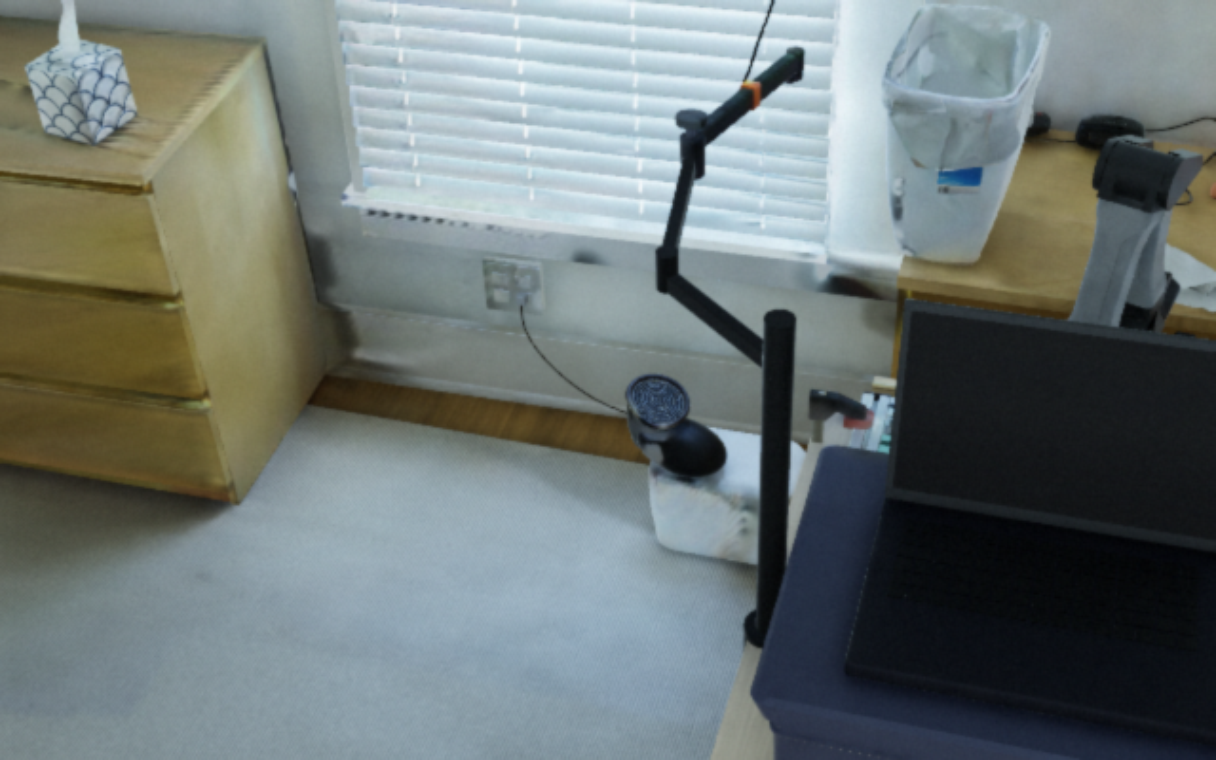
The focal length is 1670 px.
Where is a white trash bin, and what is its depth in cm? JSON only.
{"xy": [962, 75], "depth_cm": 247.0}
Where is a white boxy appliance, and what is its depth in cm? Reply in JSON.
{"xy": [719, 521], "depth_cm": 295.7}
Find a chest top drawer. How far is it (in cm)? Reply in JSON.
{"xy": [69, 236], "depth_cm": 283.9}
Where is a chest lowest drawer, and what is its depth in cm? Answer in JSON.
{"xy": [171, 430], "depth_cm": 308.3}
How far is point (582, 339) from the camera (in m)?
3.296
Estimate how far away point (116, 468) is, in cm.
319.6
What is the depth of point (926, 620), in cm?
164.8
